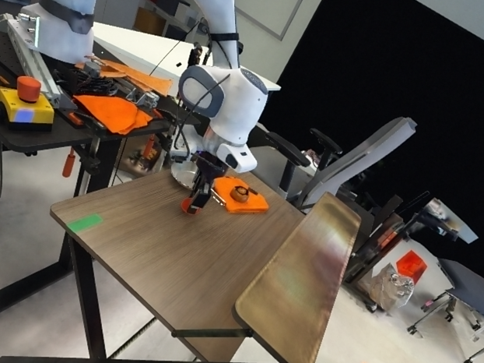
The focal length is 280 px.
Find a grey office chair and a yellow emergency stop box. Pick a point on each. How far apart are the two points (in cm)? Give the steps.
Grey office chair: pixel (292, 186), depth ~ 159.3 cm
Yellow emergency stop box: pixel (28, 111), depth ~ 58.0 cm
Offset across the image ~ 63.1 cm
Depth offset = 159.3 - 58.0 = 101.3 cm
Distance = sqrt(offset across the image**2 + depth offset**2) = sqrt(63.1**2 + 101.3**2) = 119.3 cm
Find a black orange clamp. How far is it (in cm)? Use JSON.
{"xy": [91, 163], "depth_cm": 70.4}
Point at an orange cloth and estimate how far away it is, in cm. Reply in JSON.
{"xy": [117, 118], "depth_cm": 77.0}
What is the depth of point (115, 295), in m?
1.166
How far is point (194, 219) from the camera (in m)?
0.721
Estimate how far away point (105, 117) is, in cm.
74.5
